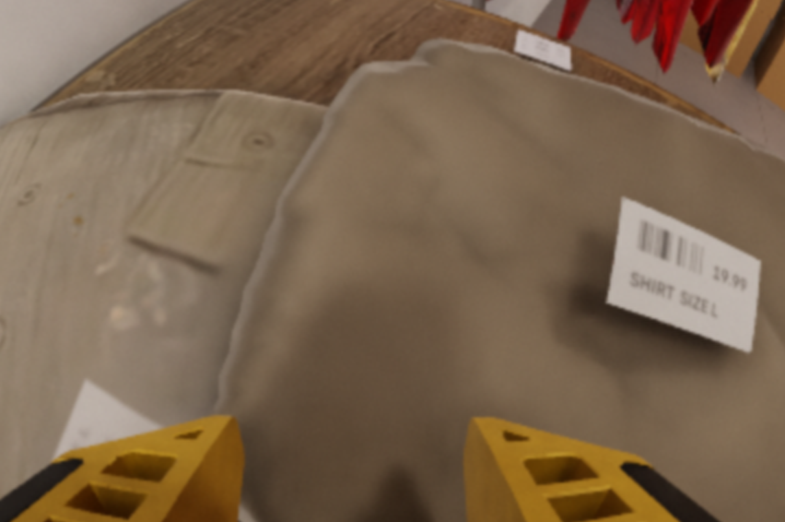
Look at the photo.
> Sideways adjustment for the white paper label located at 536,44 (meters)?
0.12 meters to the right.
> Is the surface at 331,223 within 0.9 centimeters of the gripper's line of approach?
Nope.
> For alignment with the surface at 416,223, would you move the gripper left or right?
Right.
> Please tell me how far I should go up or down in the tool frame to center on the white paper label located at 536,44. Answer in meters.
0.09 meters up.
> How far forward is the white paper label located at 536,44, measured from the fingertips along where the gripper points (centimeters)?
24 centimeters.
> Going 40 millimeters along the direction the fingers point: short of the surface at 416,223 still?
Yep.
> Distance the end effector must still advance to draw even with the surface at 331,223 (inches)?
3 inches.
